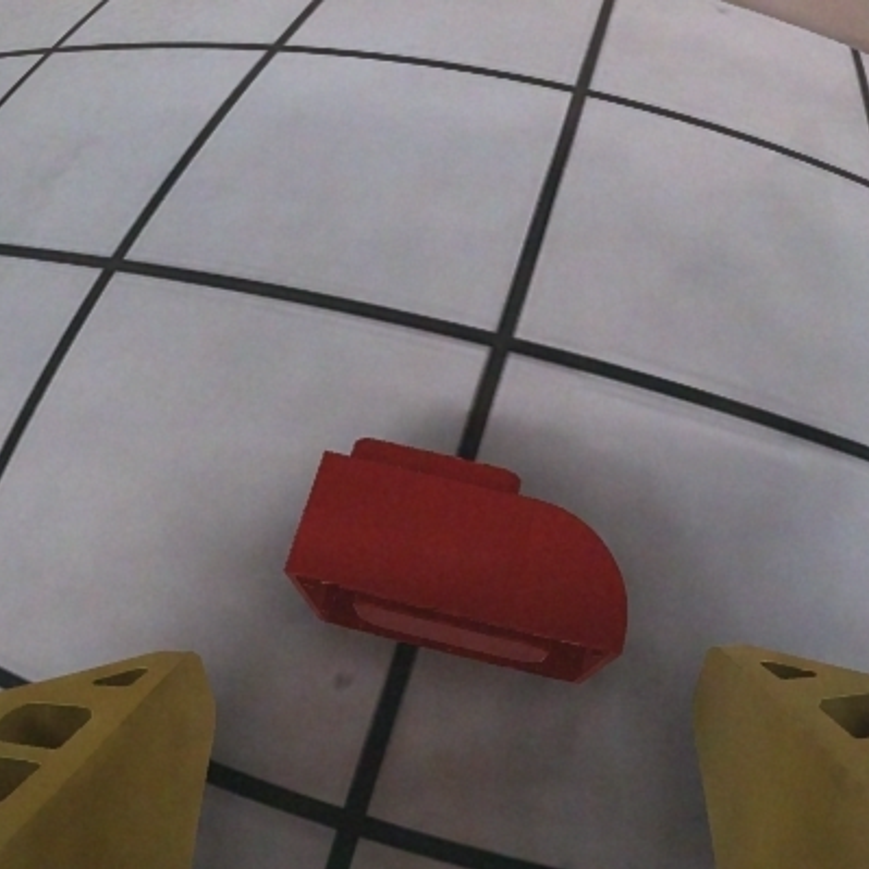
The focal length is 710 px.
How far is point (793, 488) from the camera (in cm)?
13.5
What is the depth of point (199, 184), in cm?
16.6
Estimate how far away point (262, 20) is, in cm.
19.8
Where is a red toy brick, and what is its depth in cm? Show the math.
Location: (517, 600)
Endpoints: (300, 517), (627, 598)
Span in pixels = √((627 - 300)² + (598 - 517)²) = 337 px
True span ≈ 4.7 cm
Distance from the camera = focal length × true span / span in pixels = 710 × 4.7 / 337 = 9.9 cm
